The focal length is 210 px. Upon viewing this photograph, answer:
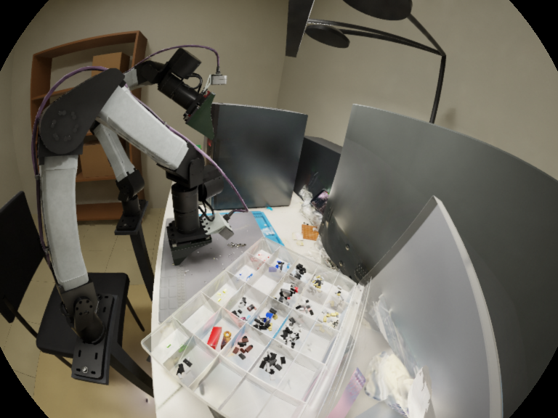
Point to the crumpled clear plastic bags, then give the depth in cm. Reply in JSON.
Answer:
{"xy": [307, 208], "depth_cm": 82.3}

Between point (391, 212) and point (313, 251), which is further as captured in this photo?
point (313, 251)

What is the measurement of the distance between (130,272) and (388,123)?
176.5cm

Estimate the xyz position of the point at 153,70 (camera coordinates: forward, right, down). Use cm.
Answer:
(39.1, -31.2, -34.7)

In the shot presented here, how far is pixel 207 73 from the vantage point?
65.68 inches

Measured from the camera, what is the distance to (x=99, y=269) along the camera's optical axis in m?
1.22

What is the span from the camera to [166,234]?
1.941 ft

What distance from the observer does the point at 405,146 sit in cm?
37.4

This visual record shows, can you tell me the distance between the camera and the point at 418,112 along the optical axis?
2.283 ft

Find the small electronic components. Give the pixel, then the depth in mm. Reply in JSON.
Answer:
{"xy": [269, 366], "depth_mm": 250}

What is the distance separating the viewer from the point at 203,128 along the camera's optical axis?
0.49 metres

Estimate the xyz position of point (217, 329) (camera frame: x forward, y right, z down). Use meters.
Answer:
(0.282, -0.094, 0.184)

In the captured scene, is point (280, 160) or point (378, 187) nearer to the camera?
point (378, 187)

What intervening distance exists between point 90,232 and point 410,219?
241.7 cm

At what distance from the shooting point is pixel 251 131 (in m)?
0.68

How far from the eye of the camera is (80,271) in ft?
0.69

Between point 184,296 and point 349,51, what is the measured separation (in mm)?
1439

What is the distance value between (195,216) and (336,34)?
1.716 feet

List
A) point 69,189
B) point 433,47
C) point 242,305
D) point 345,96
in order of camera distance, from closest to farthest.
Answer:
point 69,189 < point 242,305 < point 433,47 < point 345,96
